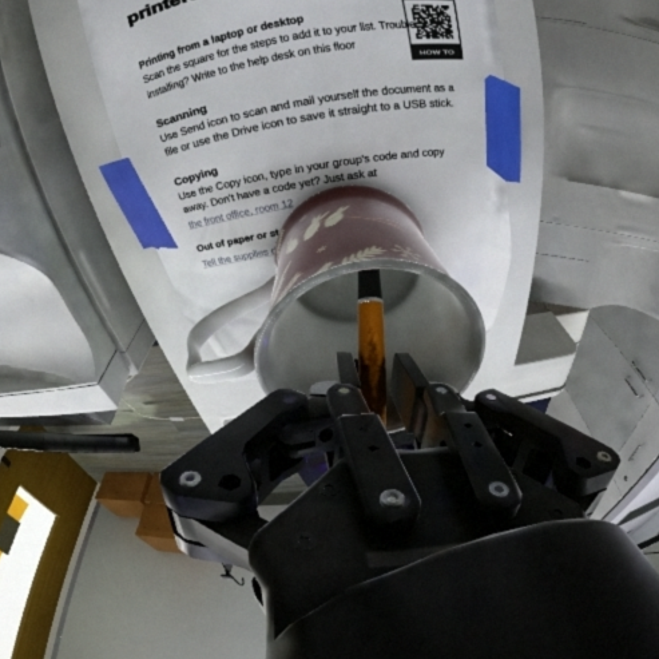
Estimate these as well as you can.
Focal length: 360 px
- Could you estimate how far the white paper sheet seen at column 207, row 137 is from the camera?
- 163mm
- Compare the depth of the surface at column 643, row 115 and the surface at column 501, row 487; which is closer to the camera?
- the surface at column 501, row 487
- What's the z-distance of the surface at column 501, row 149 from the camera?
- 172mm
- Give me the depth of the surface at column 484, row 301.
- 234mm
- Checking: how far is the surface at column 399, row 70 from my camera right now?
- 147mm
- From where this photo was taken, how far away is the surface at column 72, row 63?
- 123mm
